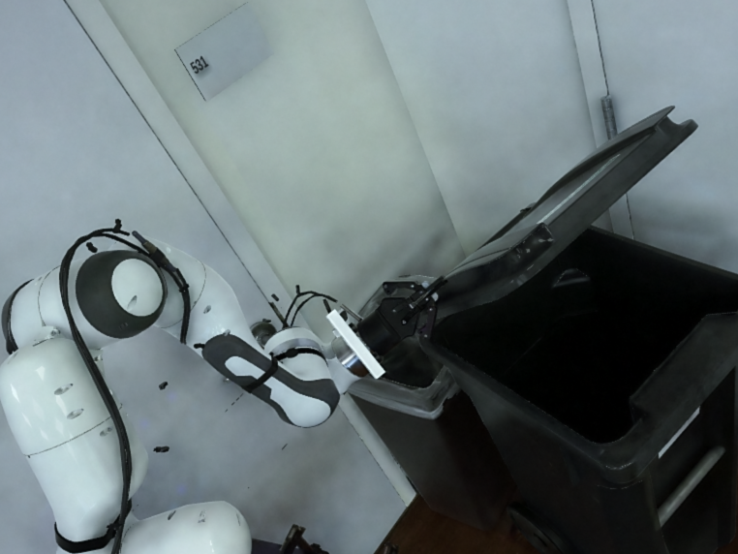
Work out how far the clamp near 296,534 is from the camera's viewpoint. [meters] Return JSON. -> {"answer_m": 1.17}
Work out how far the black bin near 589,374 is from the camera's viewpoint. [meters] Return JSON. -> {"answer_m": 1.73}
Work out how far point 473,354 is from the camera's viewpoint. [meters] Return JSON. -> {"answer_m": 1.47}
Work out how far point 371,118 is from the camera's viewpoint. [meters] Return JSON. -> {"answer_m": 1.69}
Work out how far point 107,37 is from the camera's viewpoint. [meters] Return JSON. -> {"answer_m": 1.21}
Work out how far point 521,74 is from the camera's viewpoint. [meters] Return JSON. -> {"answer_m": 1.45}
What's the 3D distance point 350,503 to the black bin near 589,374 (meters)? Return JSON. -> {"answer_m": 0.78}
